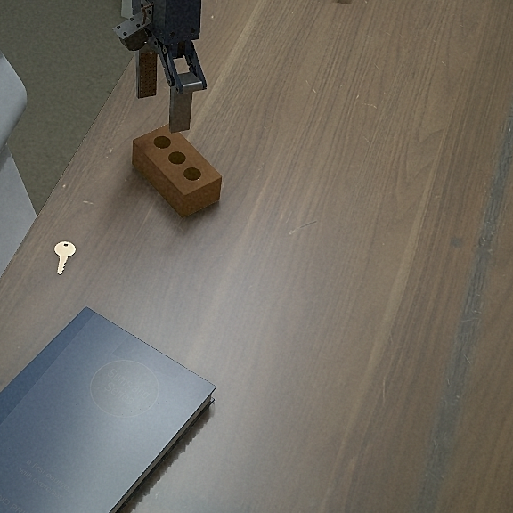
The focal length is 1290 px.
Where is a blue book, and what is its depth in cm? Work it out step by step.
Location: (129, 421)
Endpoints: (11, 381), (130, 499)
Size in the image = sqrt((130 - 11)^2 + (499 - 381)^2) = 168 px
Real size: about 16.4 cm
Depth = focal length * real size / size in the image = 1290 * 16.4 / 168 = 125.9 cm
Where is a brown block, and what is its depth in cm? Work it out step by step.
Location: (184, 164)
Endpoints: (144, 134), (208, 204)
Size in the image = sqrt((208 - 144)^2 + (204 - 134)^2) = 95 px
Real size: about 10.8 cm
Depth = focal length * real size / size in the image = 1290 * 10.8 / 95 = 146.7 cm
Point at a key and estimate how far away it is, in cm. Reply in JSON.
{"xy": [69, 249], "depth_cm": 137.9}
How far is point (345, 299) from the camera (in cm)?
137.6
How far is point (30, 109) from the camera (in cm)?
274.7
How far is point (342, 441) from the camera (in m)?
1.261
